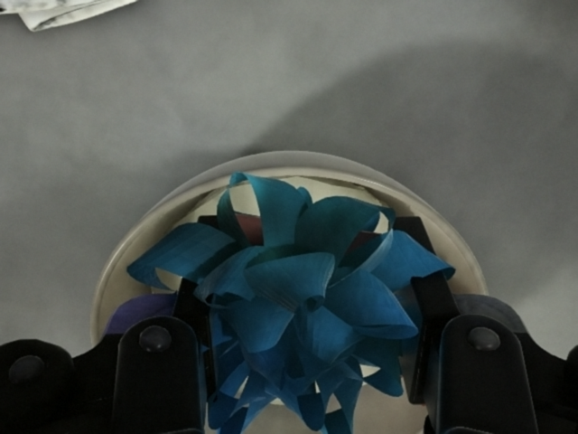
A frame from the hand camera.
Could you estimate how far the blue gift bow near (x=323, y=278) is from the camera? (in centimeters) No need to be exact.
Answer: 9
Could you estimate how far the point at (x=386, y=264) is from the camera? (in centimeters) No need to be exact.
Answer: 10
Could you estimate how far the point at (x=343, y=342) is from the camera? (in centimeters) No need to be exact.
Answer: 9
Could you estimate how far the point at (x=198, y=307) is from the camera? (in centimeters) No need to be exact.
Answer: 9
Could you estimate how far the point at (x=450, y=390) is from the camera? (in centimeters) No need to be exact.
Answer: 7
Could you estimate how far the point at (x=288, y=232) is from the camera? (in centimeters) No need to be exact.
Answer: 10
